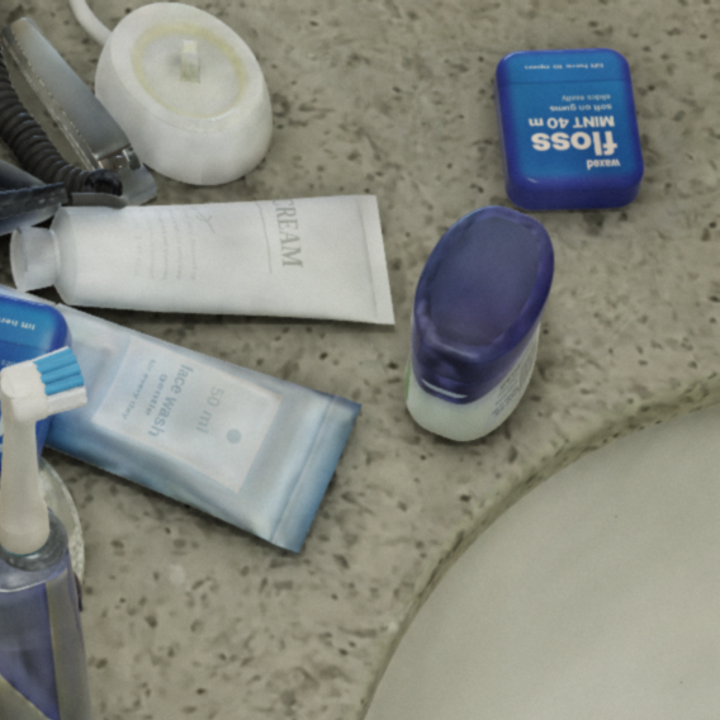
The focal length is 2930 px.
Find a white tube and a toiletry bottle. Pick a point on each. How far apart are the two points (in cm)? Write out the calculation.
White tube: at (136, 256), depth ≈ 85.9 cm
Toiletry bottle: at (510, 257), depth ≈ 82.8 cm
Difference across the image ≈ 10.7 cm
Depth difference = 85.9 - 82.8 = 3.1 cm
Straight-line distance = sqrt(difference across the image^2 + depth difference^2) = sqrt(10.7^2 + 3.1^2) = 11.1 cm
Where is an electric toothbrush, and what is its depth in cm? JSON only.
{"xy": [24, 615], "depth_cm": 68.4}
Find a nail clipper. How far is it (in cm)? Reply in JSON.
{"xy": [58, 96], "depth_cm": 90.7}
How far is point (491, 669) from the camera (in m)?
0.927
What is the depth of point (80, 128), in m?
0.900
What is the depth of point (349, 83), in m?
0.924
